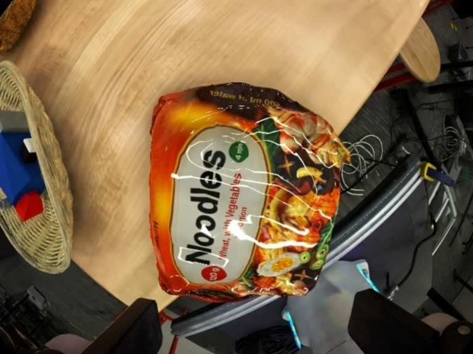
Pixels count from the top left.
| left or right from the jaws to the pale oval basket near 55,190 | left |
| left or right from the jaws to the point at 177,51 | left |
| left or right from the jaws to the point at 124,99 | left |
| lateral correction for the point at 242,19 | left: 0.3 cm |
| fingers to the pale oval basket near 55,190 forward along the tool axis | 3.3 cm |
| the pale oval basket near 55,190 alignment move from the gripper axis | left: 13.8 cm, then up: 4.6 cm |
